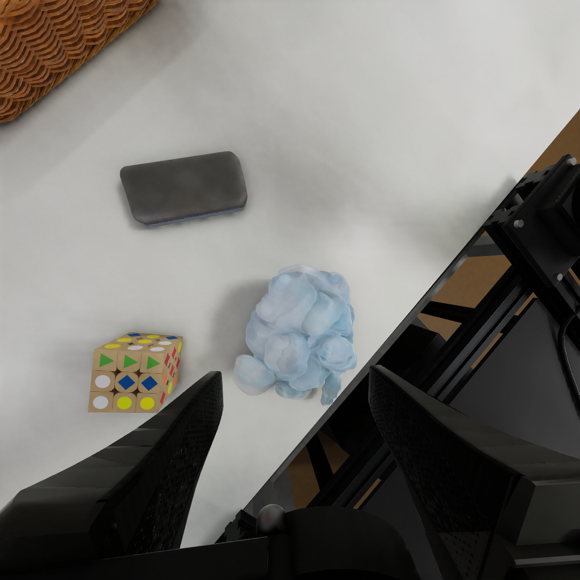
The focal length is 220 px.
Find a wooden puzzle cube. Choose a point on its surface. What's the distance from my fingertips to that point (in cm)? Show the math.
Where the fingertips would meet: at (295, 386), depth ≈ 11.5 cm
Wooden puzzle cube: at (138, 359), depth ≈ 19.3 cm
Forward = object depth - fingertip depth = 19.3 - 11.5 = 7.8 cm
Right of the fingertips ≈ -13.6 cm
Down from the fingertips ≈ 1.1 cm
Total distance = sqrt(forward^2 + right^2 + down^2) = sqrt(7.8^2 + (-13.6)^2 + 1.1^2) = 15.7 cm
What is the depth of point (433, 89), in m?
0.285
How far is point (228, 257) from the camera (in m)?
0.254
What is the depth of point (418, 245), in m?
0.298
